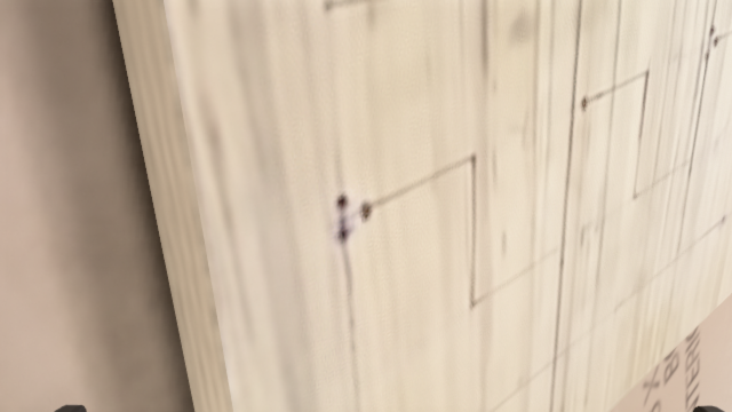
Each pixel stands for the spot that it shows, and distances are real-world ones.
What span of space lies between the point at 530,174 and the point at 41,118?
13.2 centimetres

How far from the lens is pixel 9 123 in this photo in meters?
0.13

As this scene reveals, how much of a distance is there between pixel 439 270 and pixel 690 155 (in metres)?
0.15

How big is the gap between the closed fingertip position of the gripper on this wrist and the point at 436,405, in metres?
0.10

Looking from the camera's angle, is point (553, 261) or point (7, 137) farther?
point (553, 261)

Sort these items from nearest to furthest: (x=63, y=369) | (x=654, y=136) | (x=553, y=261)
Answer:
1. (x=63, y=369)
2. (x=553, y=261)
3. (x=654, y=136)

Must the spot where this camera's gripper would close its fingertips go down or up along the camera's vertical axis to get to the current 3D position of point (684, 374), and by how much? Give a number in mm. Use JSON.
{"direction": "down", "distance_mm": 63}

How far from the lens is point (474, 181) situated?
19.3 centimetres

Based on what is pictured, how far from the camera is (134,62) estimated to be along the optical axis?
0.433ft

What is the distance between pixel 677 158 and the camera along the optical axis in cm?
28.3

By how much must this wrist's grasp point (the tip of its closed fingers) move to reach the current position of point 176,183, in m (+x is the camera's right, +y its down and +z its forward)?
(-0.038, -0.039, 0.023)

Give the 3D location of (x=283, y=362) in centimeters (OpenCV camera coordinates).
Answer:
(-1.8, 3.4, 16.2)

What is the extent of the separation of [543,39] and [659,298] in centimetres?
16.2

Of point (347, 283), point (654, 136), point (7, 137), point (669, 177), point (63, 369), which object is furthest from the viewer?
point (669, 177)

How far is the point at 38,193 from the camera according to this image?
0.13 m

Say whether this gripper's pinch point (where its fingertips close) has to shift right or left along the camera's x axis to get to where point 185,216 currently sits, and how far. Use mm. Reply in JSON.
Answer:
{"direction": "left", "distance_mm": 37}

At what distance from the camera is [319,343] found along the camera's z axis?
16.9 centimetres

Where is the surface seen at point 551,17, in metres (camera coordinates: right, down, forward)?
(0.049, -0.050, 0.196)

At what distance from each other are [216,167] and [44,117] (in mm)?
31

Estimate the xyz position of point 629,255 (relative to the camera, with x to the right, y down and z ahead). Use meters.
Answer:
(0.099, 0.019, 0.278)

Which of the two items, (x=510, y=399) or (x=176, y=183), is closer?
(x=176, y=183)

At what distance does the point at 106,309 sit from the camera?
0.15 meters

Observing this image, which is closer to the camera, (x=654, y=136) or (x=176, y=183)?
(x=176, y=183)

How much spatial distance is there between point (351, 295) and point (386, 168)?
3.1cm

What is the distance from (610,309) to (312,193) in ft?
0.55

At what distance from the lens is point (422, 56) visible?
165 mm

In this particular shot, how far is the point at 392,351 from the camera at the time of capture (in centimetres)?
18.9
